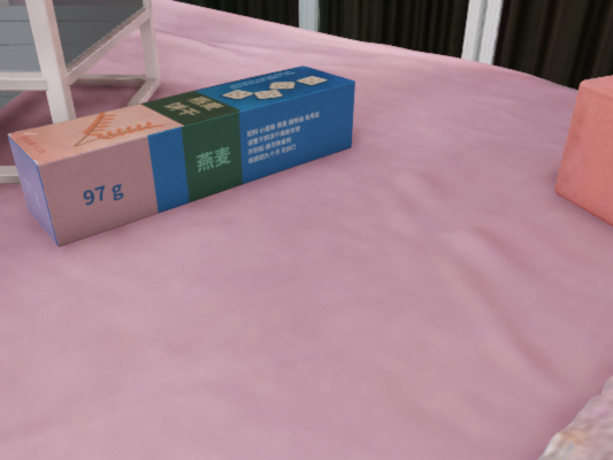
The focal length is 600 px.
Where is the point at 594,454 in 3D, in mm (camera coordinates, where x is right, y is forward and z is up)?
(86, 183, -68)

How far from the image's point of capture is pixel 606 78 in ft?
1.111

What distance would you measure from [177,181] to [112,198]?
40mm

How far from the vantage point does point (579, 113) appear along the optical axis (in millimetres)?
342

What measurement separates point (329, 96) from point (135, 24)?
189 millimetres

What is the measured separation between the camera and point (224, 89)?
1.283 ft

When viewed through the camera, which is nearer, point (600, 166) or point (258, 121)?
point (600, 166)

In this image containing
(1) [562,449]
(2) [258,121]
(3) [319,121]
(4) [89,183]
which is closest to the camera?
(1) [562,449]

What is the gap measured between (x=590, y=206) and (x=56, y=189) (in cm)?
29.2

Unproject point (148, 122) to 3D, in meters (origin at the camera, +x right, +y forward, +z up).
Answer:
(-0.089, 0.340, 0.061)

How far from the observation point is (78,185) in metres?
0.310

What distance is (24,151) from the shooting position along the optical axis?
30.6 cm

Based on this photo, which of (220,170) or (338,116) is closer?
(220,170)

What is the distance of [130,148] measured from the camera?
1.053 ft

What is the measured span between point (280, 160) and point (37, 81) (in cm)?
15.2

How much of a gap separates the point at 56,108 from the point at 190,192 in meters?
0.093

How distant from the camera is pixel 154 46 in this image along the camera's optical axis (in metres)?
0.539

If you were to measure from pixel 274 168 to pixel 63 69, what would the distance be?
0.139 m

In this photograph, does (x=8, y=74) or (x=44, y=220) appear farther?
(x=8, y=74)

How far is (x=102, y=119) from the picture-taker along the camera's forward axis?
345mm

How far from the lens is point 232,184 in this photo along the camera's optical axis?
37.6 centimetres

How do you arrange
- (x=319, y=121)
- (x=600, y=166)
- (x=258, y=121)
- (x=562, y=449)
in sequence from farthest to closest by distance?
(x=319, y=121), (x=258, y=121), (x=600, y=166), (x=562, y=449)

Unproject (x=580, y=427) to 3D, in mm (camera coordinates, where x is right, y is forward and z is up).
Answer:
(89, 199, -64)
